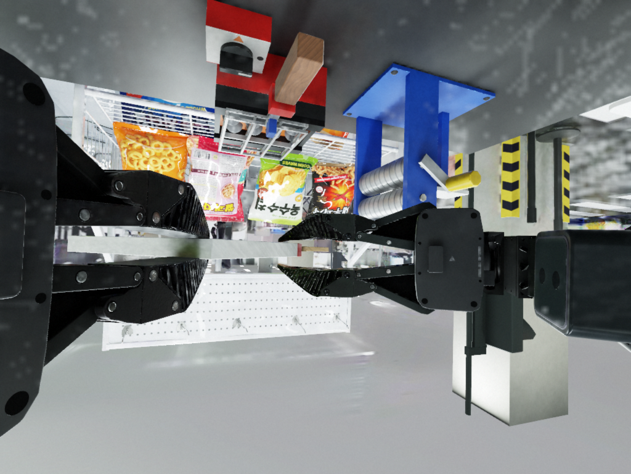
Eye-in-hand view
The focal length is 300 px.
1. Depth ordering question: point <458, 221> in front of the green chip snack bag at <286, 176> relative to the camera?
yes
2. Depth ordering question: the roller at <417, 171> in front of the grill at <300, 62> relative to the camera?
no
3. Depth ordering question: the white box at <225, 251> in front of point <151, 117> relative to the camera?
yes
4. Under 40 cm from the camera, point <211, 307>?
no
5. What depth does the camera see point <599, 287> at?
12.3 cm
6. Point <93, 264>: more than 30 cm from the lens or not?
no
